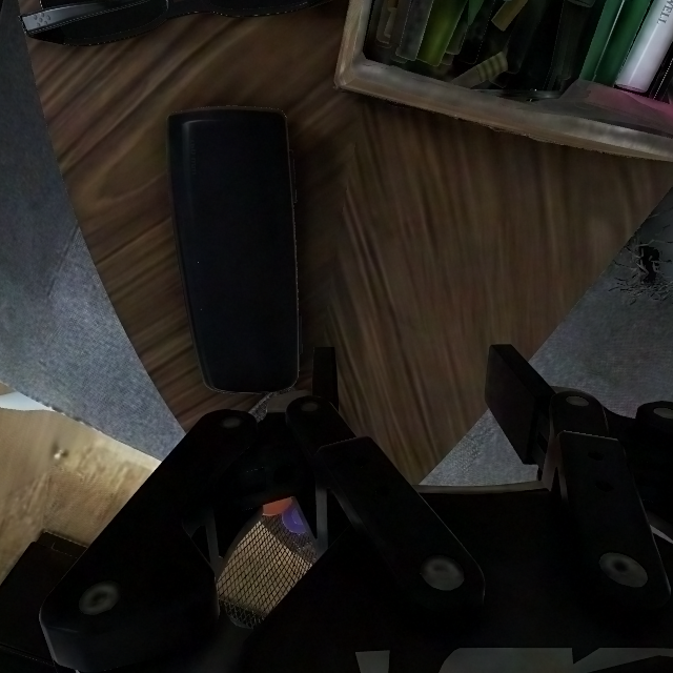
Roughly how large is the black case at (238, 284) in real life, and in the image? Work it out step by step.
Actual span ~ 15.1 cm
Opposite edges: (226, 106), (246, 394)
Apparent span = sqrt((246 - 226)**2 + (394 - 106)**2) = 289 px
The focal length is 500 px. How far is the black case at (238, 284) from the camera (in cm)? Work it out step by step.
Depth = focal length * actual span / apparent span = 500 * 15.1 / 289 = 26.1 cm
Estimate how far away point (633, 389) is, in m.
0.853
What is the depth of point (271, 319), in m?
0.270
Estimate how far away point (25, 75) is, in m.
0.690
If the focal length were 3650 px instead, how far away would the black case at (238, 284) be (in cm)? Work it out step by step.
Depth = focal length * actual span / apparent span = 3650 * 15.1 / 289 = 190.7 cm
